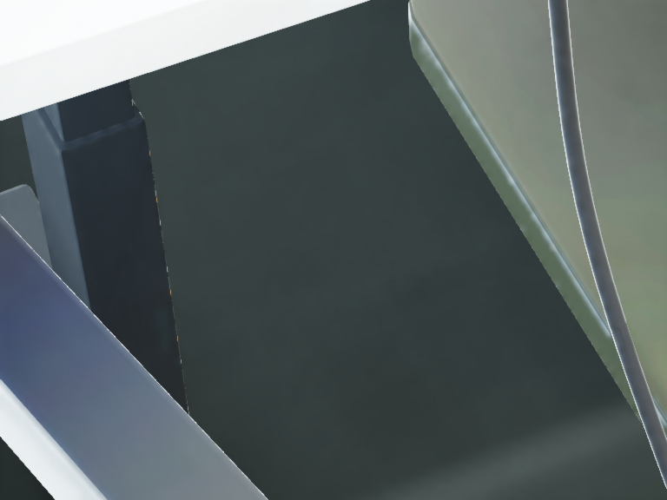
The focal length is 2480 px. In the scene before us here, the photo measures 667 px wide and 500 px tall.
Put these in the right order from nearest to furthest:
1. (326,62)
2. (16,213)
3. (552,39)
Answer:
1. (552,39)
2. (16,213)
3. (326,62)

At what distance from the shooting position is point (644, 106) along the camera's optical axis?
74.3 cm

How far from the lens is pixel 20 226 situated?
1.84 meters

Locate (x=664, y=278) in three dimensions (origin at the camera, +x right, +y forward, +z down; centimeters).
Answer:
(9.4, 69.9, 0.8)

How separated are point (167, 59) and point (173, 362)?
67.9 centimetres

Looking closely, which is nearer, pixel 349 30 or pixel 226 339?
pixel 226 339

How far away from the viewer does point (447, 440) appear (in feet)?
5.67

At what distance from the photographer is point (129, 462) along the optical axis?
14.95 inches

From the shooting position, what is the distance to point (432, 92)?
1.95 metres

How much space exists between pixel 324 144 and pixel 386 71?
0.09 m

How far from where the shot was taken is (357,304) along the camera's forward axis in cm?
181.3

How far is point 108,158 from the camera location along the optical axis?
4.386 ft

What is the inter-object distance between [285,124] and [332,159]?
0.176 ft

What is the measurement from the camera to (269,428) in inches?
68.57

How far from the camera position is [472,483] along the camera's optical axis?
1702 millimetres

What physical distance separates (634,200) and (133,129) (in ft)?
2.11

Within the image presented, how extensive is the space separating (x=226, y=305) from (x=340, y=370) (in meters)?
0.11

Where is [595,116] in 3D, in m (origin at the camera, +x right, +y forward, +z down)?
(0.078, 0.741, -0.040)

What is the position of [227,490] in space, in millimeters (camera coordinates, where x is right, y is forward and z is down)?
(-16, 375, 37)

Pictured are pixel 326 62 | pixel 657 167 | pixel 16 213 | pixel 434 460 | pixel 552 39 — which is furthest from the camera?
pixel 326 62

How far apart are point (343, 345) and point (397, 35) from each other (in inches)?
12.75

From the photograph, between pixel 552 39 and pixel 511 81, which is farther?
pixel 511 81

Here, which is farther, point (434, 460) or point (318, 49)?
point (318, 49)
